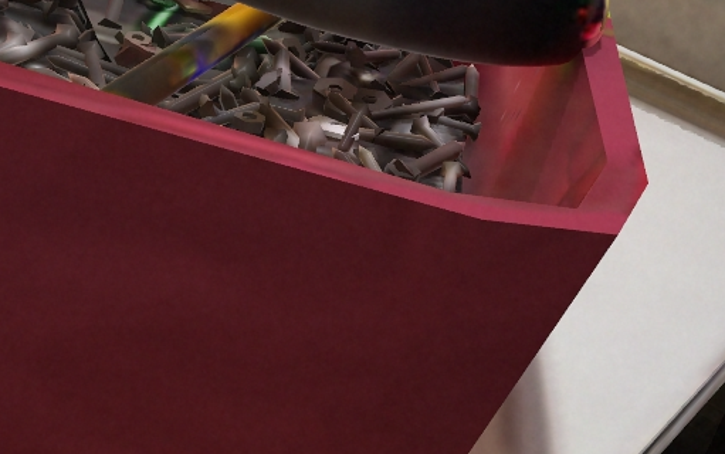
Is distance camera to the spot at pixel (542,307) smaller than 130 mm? No
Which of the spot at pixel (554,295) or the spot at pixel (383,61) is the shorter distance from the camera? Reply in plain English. Closer: the spot at pixel (554,295)
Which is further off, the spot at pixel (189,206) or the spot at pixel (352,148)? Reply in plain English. the spot at pixel (352,148)
